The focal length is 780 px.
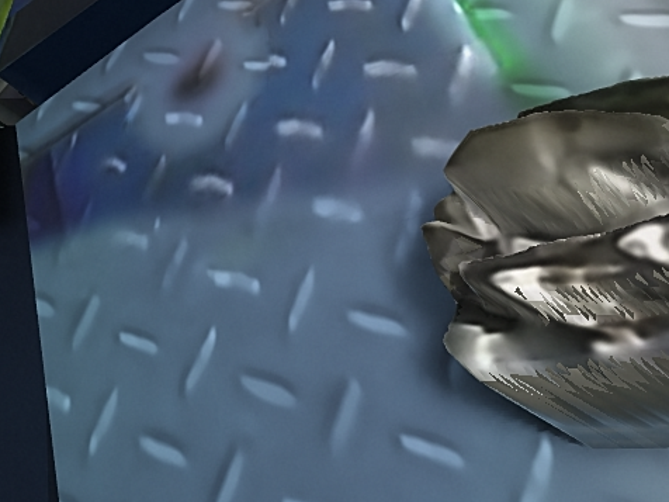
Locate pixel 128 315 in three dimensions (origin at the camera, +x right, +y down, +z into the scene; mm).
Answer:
(-77, 24, 305)

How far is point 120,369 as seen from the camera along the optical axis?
29.5 centimetres

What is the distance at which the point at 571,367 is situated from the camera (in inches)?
7.27

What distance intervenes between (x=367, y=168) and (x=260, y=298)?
5.9cm

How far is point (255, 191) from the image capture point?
0.985 ft

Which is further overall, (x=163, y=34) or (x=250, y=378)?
(x=163, y=34)

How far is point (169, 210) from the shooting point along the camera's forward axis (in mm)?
318

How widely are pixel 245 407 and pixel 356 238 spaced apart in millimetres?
67

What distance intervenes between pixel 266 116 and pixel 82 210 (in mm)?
93

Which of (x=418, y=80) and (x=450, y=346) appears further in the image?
(x=418, y=80)

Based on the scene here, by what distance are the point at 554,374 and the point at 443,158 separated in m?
0.100

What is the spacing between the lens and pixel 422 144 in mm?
272

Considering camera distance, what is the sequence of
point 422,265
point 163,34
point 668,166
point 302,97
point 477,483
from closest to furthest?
point 668,166
point 477,483
point 422,265
point 302,97
point 163,34

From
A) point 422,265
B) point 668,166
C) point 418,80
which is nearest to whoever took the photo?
point 668,166

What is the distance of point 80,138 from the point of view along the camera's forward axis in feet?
1.201

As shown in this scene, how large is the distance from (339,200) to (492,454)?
0.106m

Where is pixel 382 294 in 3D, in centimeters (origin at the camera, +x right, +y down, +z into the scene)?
(1.6, 1.4, 25.4)

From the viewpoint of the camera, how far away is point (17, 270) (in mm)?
390

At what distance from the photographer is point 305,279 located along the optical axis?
0.892 ft

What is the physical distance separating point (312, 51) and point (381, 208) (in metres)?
0.087

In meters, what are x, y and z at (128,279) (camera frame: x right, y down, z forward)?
(-0.080, 0.011, 0.313)

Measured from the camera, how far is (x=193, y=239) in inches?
12.02

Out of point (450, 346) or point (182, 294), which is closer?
point (450, 346)
